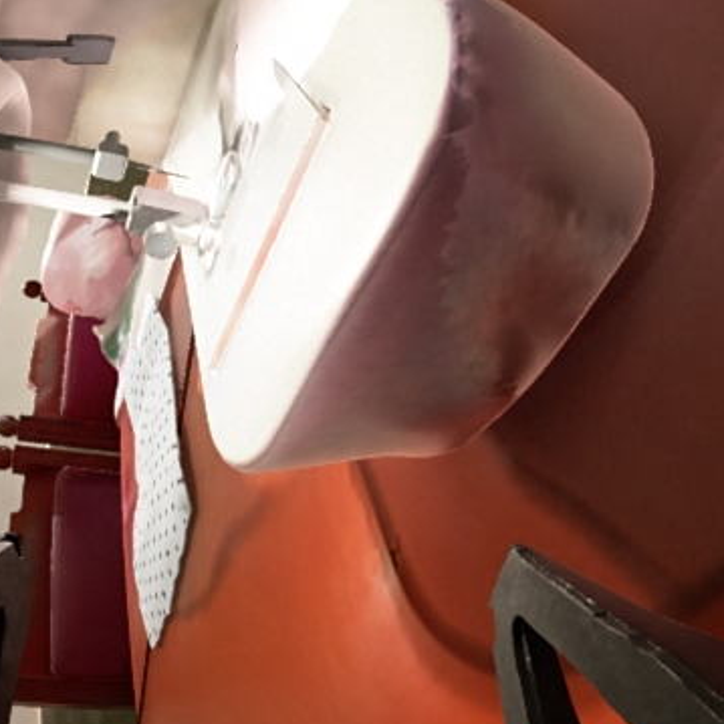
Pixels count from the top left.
Distance between the white polka dot fabric at <152, 394> and the spot at <198, 150> please
[cm] Answer in JSON.
Answer:
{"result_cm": 47.5}
Looking at this photo, what's the depth of the spot at <261, 333> in cm? Answer in JSON.
Answer:
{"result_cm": 13.1}
Figure out the depth difference between the spot at <97, 345> and the closer white polka dot fabric at <152, 394>
[cm] Answer in JSON.
Answer:
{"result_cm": 40.9}
How much distance separates the camera from the spot at <170, 519> in cm? Answer in JSON.
Answer:
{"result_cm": 48.8}
Estimate how far from the lens the spot at <83, 583> is. [cm] Answer in JSON.
Answer:
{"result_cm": 70.2}
